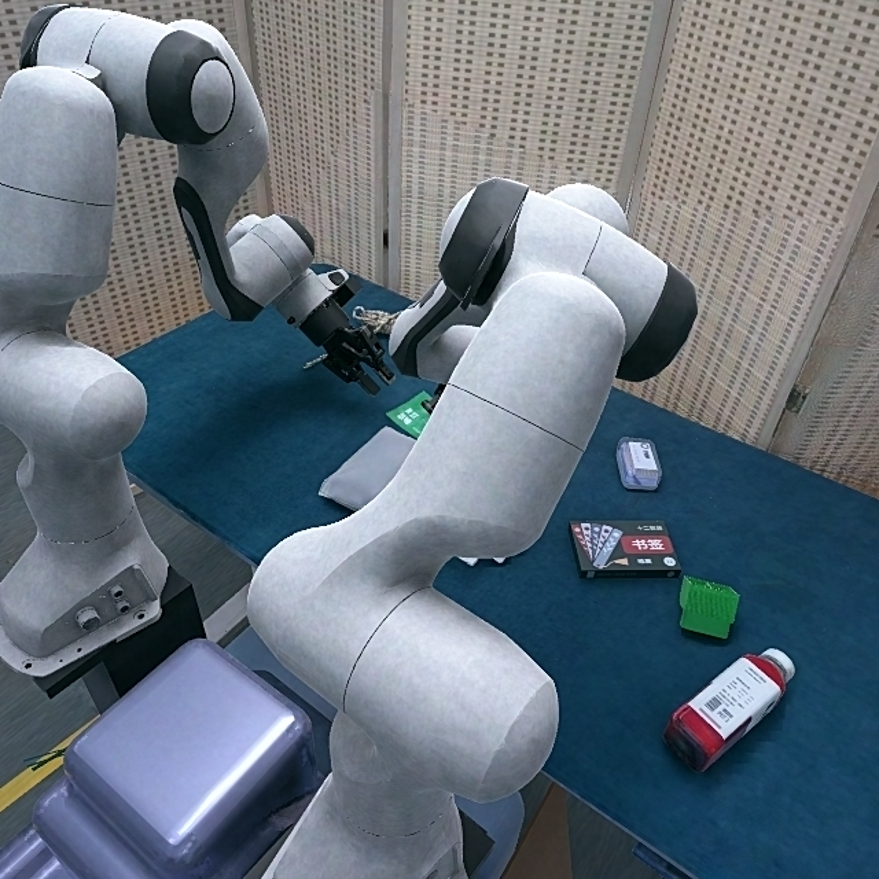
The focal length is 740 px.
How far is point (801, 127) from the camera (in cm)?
107.2
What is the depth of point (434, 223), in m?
1.56
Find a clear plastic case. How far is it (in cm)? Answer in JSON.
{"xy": [640, 464], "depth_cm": 118.0}
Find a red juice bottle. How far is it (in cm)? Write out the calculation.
Position in the image: (703, 718)
Edges: (706, 685), (748, 731)
Size in the image = √((748 - 706)² + (731 - 685)²) = 62 px
Actual size ≈ 6.9 cm
Depth = focal length · actual size / size in the image = 740 · 6.9 / 62 = 82.4 cm
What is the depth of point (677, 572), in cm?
104.3
